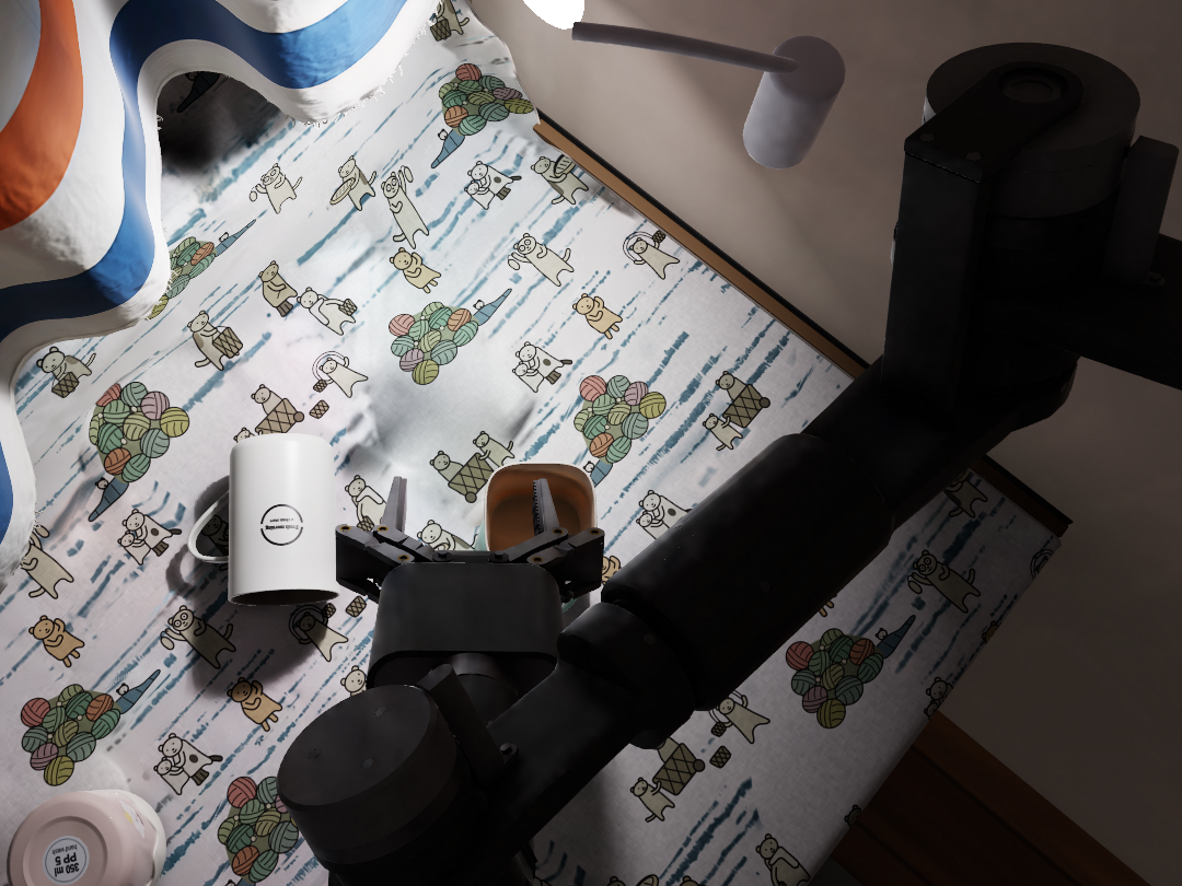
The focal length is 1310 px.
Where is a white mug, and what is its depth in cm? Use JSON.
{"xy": [285, 569], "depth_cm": 91.6}
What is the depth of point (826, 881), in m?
1.598
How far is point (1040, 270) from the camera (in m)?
0.491
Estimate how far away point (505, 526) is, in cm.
91.0
